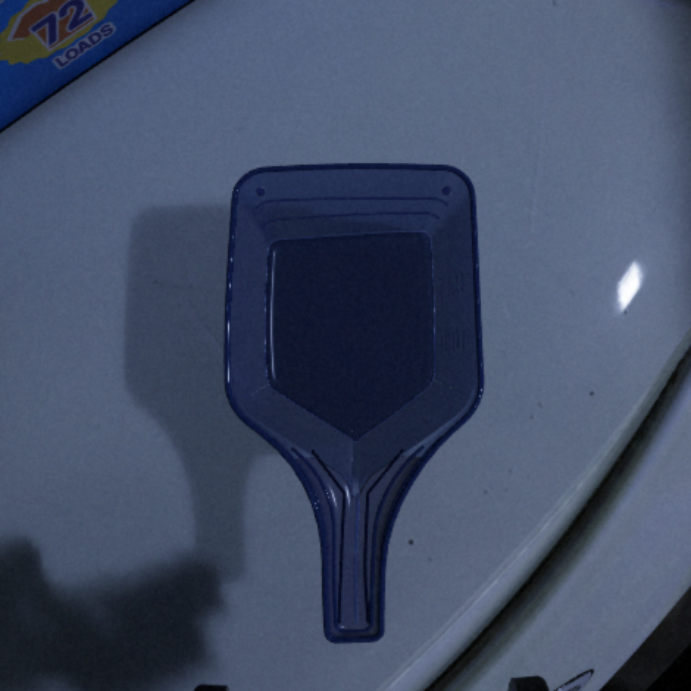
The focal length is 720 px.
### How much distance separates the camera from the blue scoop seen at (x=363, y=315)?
0.248 meters, roughly.

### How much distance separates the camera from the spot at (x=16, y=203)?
0.246 meters, roughly.

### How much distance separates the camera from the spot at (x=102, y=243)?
0.247 meters, roughly.

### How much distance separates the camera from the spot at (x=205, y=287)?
0.247 meters, roughly.

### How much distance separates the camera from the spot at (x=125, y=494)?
0.247 meters, roughly.

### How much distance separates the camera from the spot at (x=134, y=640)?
0.247 meters, roughly.

